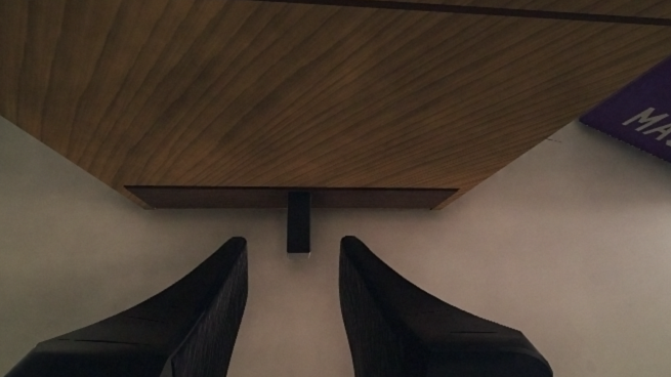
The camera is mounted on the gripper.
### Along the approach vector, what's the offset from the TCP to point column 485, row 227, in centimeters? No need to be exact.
5cm

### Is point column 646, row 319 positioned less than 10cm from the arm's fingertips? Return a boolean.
false

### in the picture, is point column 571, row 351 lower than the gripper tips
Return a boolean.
true

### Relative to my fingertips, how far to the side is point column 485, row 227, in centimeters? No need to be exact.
10cm right

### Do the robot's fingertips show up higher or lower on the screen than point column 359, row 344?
higher

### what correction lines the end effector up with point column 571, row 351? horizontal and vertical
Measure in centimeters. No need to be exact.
13cm right, then 6cm down

